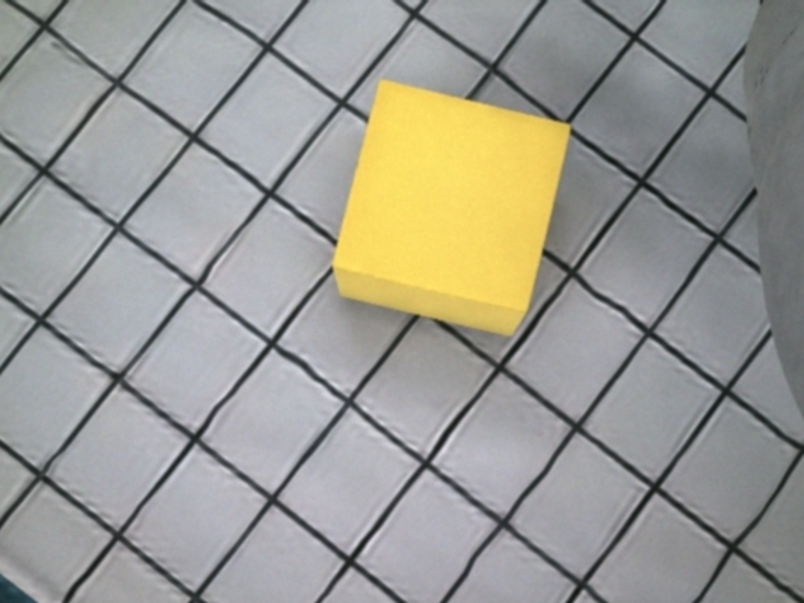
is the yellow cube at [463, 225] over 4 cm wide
Yep.
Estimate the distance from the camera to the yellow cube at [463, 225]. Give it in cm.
52.2 cm.
